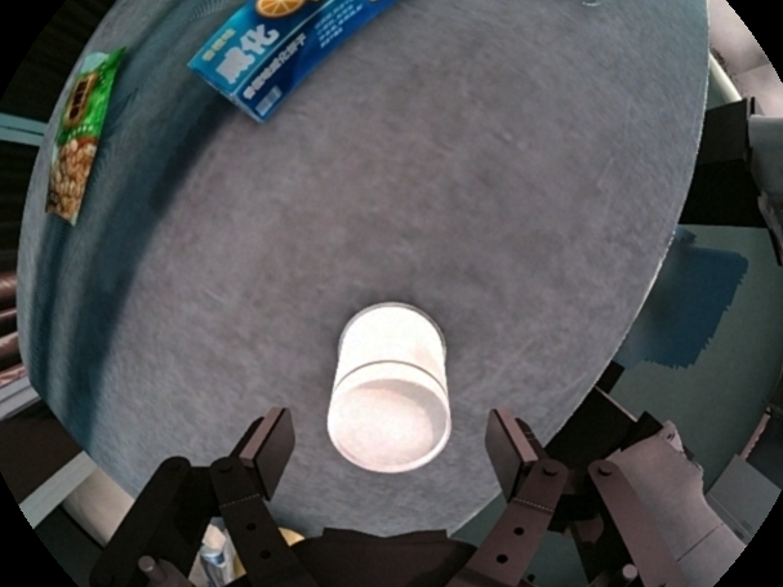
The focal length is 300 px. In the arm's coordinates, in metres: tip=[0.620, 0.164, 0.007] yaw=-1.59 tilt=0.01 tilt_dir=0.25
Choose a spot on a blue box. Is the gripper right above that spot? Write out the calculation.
Blue box: at (275, 29)
Going straight down, the gripper lands at: (392, 356)
Gap right in the image ≈ -0.067 m
Gap up in the image ≈ 0.209 m
Image right, in the arm's axes = (cos(yaw), sin(yaw)) = (cos(-1.59), sin(-1.59)) = (-0.019, -1.000)
Image up, in the arm's axes = (-sin(yaw), cos(yaw)) = (1.000, -0.019)
Move = gap right · image right + gap up · image up = -0.067 · (-0.019, -1.000) + 0.209 · (1.000, -0.019) = (0.210, 0.063) m
New position = tip + move = (0.620, 0.164) + (0.210, 0.063) = (0.830, 0.227) m
Length of the move = √(0.210² + 0.063²) = 0.219 m
Lined up (within 0.02 m)? 0.219 ≥ 0.02, so no
